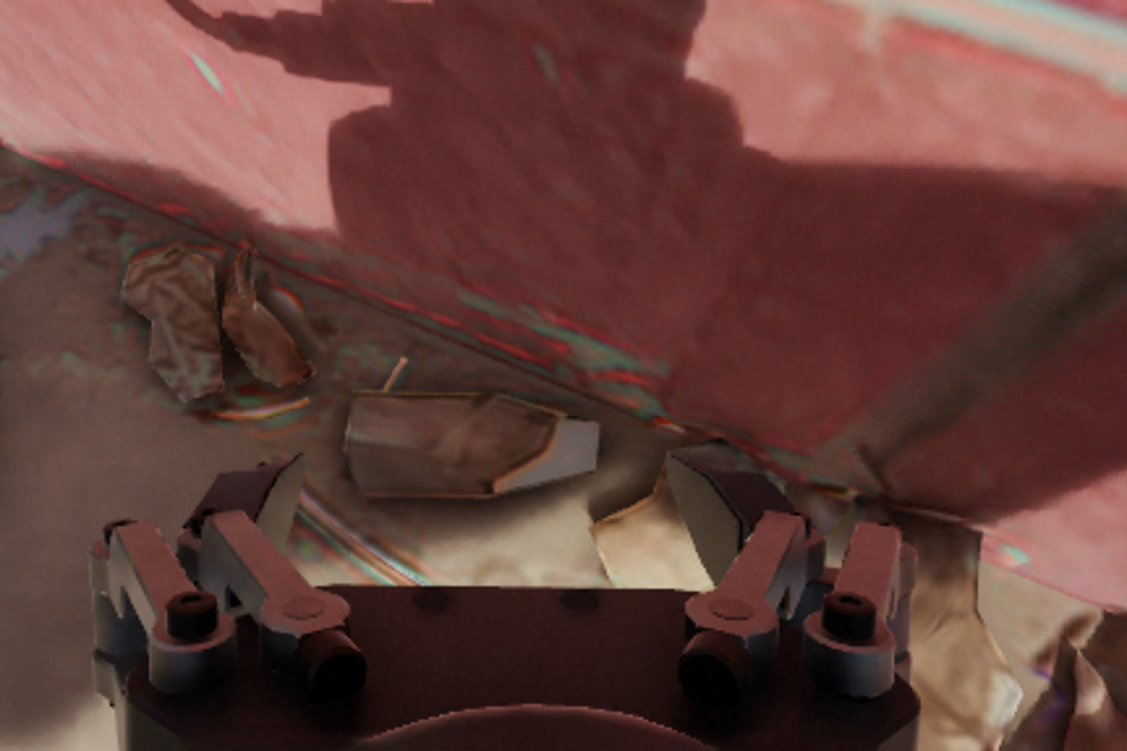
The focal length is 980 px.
Looking through the camera, the flat angular scrap at pixel <424, 443> is about 284 mm away.
The image puts the brown leaf at pixel <192, 338> at a depth of 299 mm.
In the real world, the longest dimension of the flat angular scrap at pixel <424, 443> is about 73 mm.
